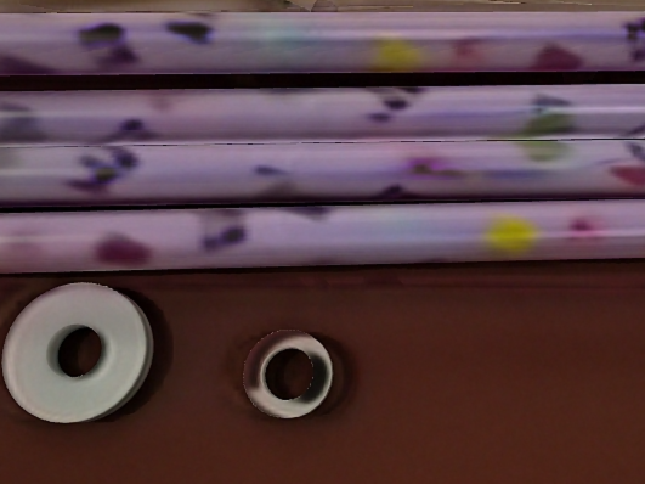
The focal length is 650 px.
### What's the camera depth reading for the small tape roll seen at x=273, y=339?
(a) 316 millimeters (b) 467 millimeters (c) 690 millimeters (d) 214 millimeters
(a)

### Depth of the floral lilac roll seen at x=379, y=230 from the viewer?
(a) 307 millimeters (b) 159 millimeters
(a)

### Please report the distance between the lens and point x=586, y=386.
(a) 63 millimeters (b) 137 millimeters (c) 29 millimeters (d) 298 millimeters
(d)

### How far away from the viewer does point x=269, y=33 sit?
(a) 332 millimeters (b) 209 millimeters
(a)

